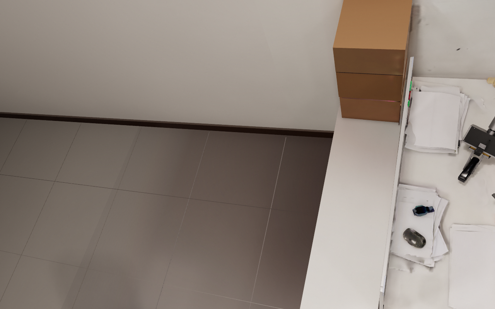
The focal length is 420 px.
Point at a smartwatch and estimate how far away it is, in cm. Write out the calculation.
Position in the image: (424, 209)
Endpoints: (413, 212), (433, 207)
Size in the image = √((433 − 413)² + (212 − 207)²) = 21 px
True size ≈ 8.9 cm
Distance = focal length × true size / size in the image = 420 × 8.9 / 21 = 178.0 cm
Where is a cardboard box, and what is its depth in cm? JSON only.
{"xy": [359, 88], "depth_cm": 192.5}
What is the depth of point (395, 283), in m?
1.741
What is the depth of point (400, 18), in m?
1.709
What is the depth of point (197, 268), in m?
2.731
